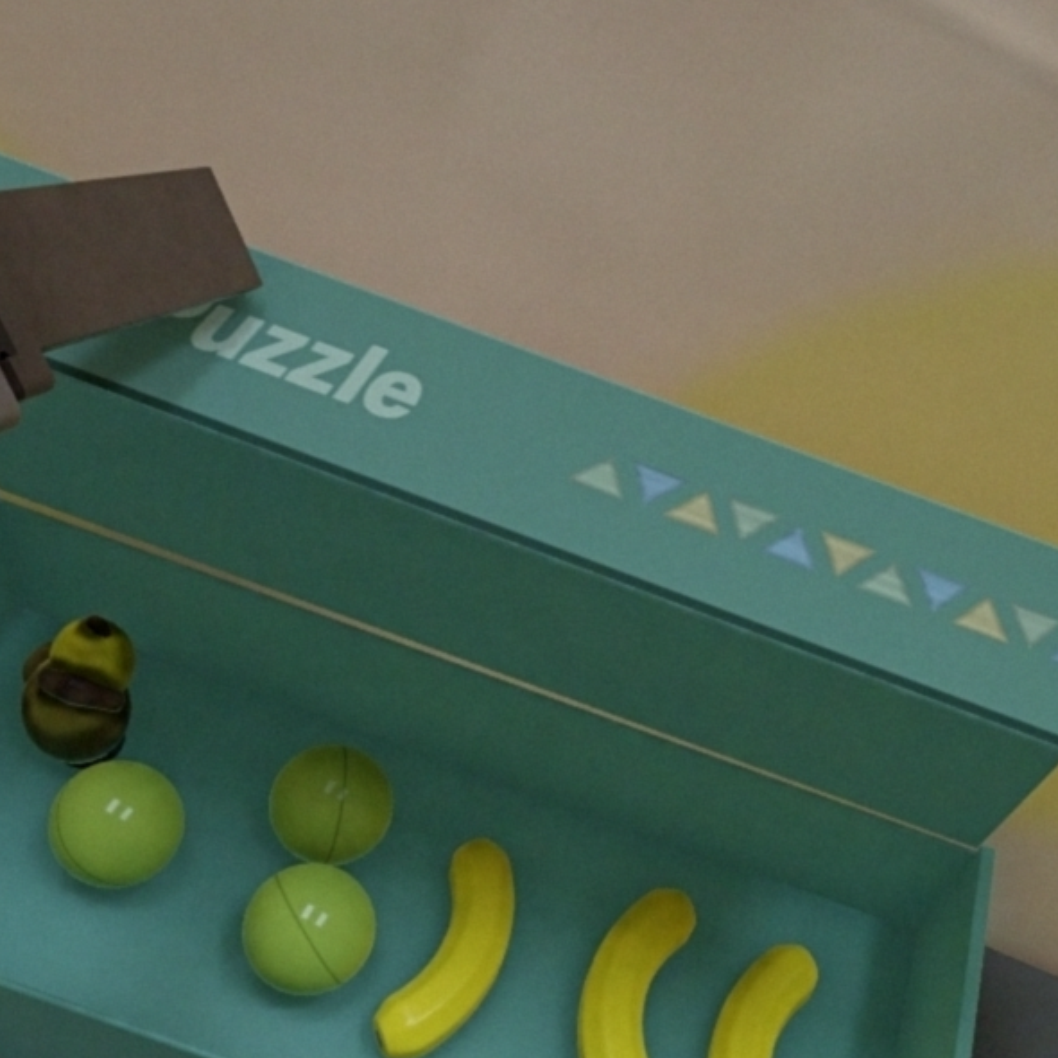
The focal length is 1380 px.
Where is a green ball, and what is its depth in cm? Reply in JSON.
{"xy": [334, 931], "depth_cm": 35.2}
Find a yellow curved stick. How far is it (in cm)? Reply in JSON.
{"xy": [633, 949], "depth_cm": 38.2}
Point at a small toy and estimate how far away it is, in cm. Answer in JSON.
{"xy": [88, 655], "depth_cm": 37.5}
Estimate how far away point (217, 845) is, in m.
0.394
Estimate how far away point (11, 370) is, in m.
0.172
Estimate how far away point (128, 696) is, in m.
0.393
